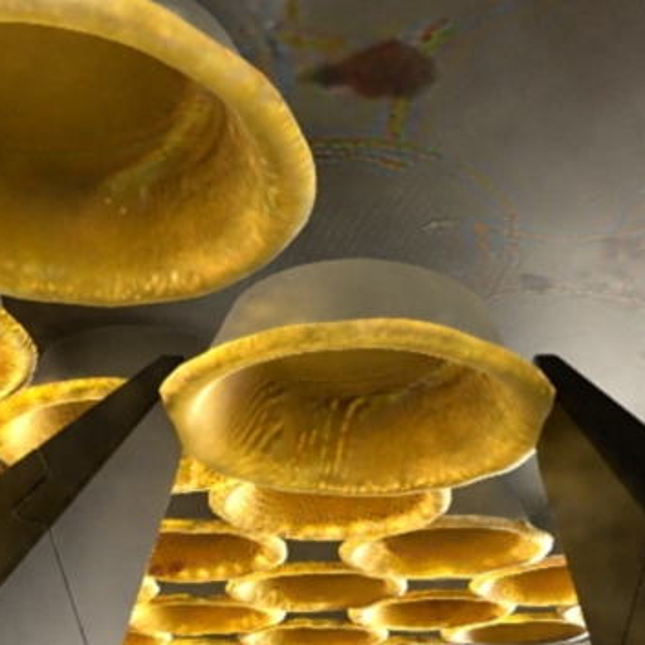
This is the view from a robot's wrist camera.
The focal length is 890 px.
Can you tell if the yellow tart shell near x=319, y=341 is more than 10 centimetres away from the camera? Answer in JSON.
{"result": true}
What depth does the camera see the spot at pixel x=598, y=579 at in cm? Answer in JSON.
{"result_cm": 12.4}
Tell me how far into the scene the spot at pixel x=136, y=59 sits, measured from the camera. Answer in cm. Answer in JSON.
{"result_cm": 12.0}
